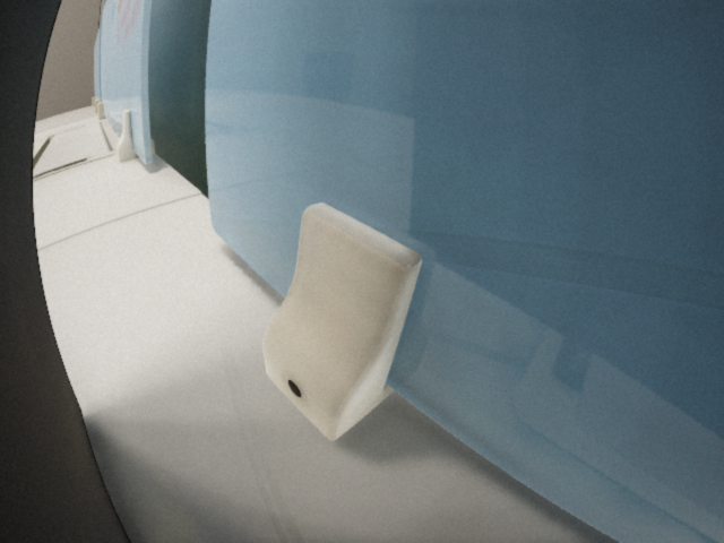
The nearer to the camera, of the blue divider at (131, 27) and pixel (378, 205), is pixel (378, 205).
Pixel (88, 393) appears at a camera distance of 6.9cm.
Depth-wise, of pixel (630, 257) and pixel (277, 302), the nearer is pixel (630, 257).
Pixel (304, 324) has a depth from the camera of 7.6cm.
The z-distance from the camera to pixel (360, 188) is 6.5cm.
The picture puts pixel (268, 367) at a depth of 8.6cm.
